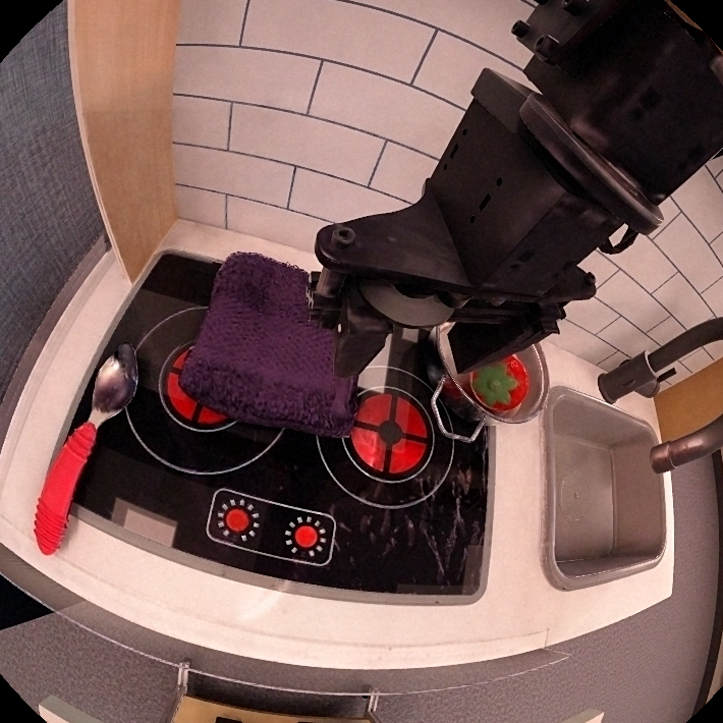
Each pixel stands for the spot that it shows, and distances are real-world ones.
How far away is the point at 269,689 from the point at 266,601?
0.77m

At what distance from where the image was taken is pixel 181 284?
201mm

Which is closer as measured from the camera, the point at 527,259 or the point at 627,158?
the point at 627,158

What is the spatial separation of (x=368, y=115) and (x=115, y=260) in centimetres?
20.8

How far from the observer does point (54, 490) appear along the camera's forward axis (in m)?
0.11

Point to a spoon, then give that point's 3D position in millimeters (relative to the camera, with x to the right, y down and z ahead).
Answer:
[50,524], at (-165, 84, 102)

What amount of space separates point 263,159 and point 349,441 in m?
0.19

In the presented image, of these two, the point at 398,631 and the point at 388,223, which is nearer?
the point at 388,223

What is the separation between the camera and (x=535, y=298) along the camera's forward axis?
0.09 meters

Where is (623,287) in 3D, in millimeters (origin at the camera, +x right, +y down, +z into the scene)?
(219, -63, 209)

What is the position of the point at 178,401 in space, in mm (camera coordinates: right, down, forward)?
(-105, 22, 167)

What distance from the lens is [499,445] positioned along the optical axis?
22.1 centimetres

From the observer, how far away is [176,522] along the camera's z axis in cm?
13.8

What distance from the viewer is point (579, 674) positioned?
2.055 feet

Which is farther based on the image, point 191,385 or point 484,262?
point 191,385

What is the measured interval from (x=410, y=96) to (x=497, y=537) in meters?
0.28

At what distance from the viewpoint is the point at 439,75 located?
12.2 centimetres

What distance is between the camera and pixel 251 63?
0.12 m
